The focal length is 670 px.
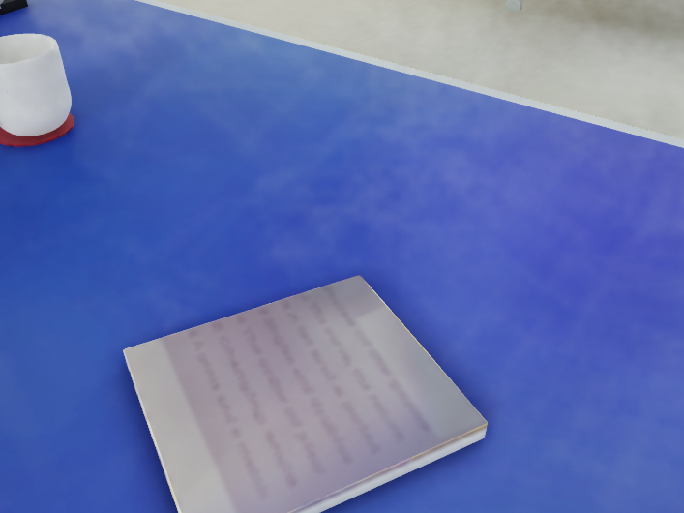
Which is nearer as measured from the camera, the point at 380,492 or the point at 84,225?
the point at 380,492

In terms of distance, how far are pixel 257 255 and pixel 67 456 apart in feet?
0.751

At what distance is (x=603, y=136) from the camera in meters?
0.749

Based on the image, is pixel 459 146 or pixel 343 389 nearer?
pixel 343 389

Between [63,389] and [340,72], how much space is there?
57.2cm

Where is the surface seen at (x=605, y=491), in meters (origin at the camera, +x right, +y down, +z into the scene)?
(0.156, 0.140, 0.408)

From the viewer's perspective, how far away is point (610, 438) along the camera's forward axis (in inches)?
17.22

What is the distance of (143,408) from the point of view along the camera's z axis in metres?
0.432

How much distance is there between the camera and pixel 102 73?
0.879 meters

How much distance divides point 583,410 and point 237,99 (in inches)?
21.70

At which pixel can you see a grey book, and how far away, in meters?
(220, 402), 0.437 meters

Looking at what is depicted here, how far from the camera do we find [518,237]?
1.982 ft

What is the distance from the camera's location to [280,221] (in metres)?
0.620

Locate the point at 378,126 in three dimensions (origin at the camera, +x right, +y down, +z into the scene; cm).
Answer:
(4.1, -14.8, 76.6)

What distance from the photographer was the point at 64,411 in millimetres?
446

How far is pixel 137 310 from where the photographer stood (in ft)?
1.720

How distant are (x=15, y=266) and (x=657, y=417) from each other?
50.8 centimetres

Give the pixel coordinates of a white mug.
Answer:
(16,90)

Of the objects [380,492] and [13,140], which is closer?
[380,492]
